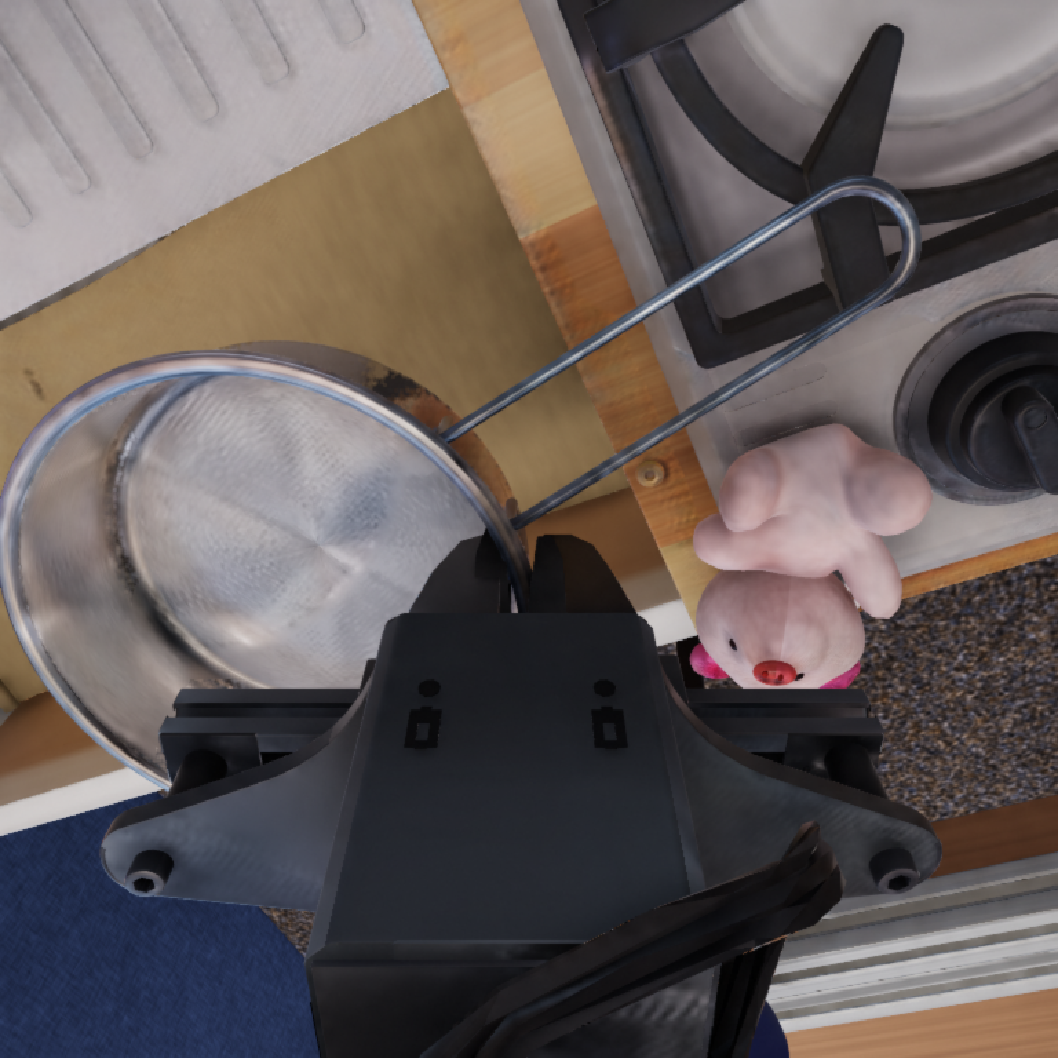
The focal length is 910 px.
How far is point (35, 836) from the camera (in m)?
0.891
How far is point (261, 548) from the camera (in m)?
0.187
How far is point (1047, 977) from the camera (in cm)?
29.0
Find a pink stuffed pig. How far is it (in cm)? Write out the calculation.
Pixel: (814, 621)
Endpoints: (695, 527), (902, 590)
Apparent span = sqrt((902 - 695)^2 + (590 - 527)^2) = 216 px
Real span ≈ 4.7 cm
Distance = focal length * real span / apparent span = 910 * 4.7 / 216 = 19.8 cm
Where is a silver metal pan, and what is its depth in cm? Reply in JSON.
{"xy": [161, 480], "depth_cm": 18.1}
